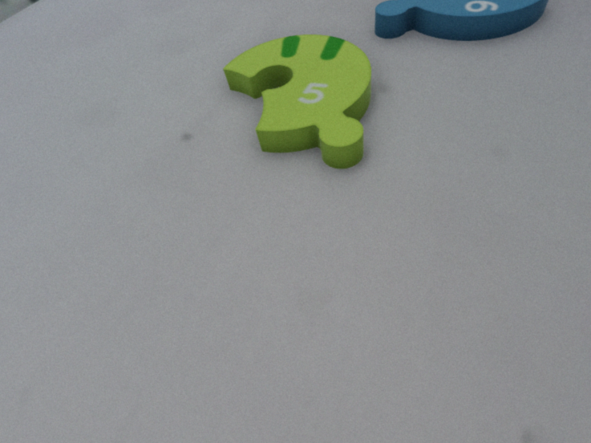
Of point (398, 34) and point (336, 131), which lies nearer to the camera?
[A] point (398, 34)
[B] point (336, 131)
B
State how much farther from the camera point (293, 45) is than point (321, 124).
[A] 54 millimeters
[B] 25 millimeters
B
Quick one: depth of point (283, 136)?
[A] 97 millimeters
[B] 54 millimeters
A
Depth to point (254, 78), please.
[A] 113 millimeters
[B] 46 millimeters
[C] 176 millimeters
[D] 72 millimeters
A
